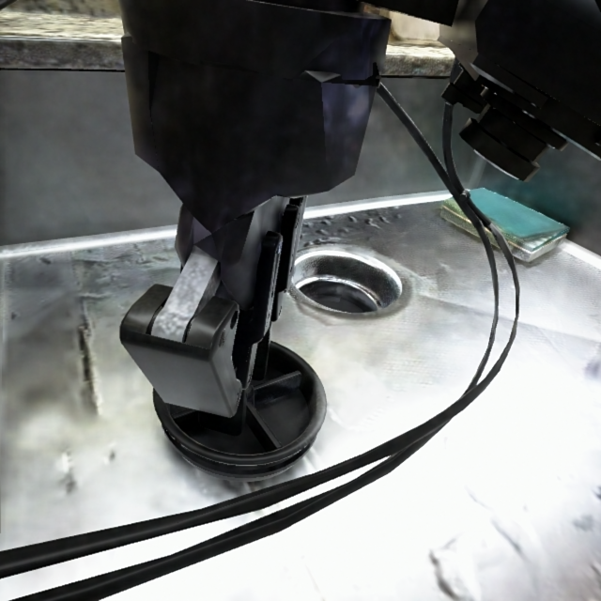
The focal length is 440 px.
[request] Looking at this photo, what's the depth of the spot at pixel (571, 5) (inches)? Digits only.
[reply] 2.7
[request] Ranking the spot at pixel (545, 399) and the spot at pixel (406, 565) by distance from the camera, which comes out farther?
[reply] spot at pixel (545, 399)
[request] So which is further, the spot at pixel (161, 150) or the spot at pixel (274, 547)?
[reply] spot at pixel (274, 547)
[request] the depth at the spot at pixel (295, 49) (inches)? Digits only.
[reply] 4.1
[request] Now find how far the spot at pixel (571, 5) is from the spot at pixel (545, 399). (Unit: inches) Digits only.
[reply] 10.3
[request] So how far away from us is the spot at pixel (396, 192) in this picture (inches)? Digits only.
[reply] 20.1
